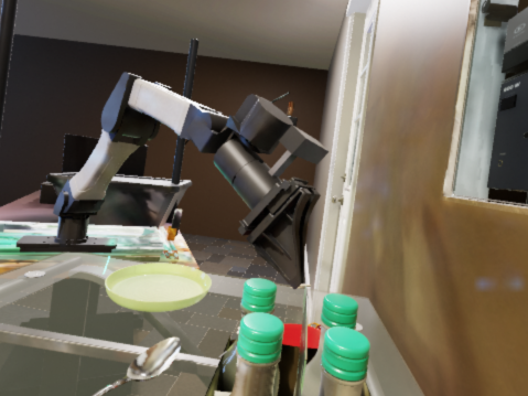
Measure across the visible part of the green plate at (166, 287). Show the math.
Real size: about 18.3 cm
Endpoints: (106, 287), (210, 287)
Size in the image = 210 - 106 = 104 px
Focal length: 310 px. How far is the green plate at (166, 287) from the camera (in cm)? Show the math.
Distance from the camera = focal length * real size / size in the image = 310 * 18.3 / 104 = 54.5 cm
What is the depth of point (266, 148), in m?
0.415
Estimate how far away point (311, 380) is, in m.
0.221
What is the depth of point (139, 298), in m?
0.535
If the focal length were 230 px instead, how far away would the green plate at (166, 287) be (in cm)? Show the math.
Distance from the camera = focal length * real size / size in the image = 230 * 18.3 / 104 = 40.5 cm
